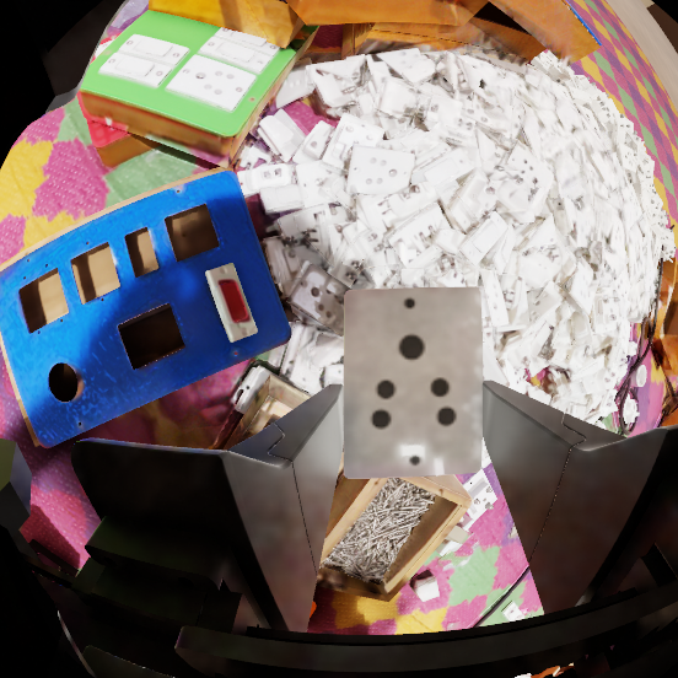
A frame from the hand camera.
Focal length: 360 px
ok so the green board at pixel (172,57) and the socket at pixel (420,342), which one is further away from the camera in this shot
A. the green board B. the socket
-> A
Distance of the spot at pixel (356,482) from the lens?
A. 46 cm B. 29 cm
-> B
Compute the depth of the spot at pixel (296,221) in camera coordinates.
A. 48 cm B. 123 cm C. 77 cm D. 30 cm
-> D
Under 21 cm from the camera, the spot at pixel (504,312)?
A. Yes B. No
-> B
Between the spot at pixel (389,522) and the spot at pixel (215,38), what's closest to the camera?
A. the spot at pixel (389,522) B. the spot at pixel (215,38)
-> B
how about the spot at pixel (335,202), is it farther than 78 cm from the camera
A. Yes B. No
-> B
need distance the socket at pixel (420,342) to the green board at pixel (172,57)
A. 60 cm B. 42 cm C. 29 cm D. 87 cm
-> C
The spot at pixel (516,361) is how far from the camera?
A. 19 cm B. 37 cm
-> B
